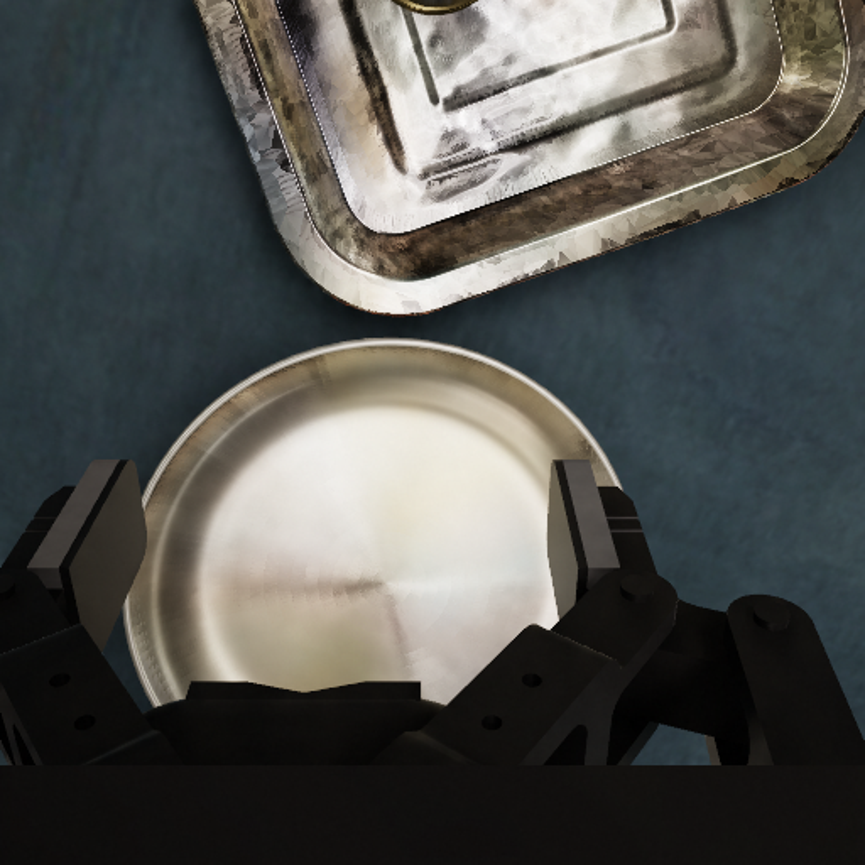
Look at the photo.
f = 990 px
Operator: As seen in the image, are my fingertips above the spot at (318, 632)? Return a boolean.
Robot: true
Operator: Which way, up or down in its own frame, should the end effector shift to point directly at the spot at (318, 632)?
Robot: down
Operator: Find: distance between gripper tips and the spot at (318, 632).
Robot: 99 millimetres
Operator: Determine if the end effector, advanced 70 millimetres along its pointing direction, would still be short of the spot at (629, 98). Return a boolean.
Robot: true
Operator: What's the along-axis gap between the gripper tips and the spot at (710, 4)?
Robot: 162 millimetres
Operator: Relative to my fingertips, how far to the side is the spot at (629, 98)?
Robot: right by 78 millimetres
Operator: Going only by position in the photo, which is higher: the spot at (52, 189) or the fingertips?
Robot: the spot at (52, 189)
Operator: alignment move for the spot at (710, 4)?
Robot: right by 102 millimetres, up by 75 millimetres
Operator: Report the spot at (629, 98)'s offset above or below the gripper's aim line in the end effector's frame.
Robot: up by 49 millimetres
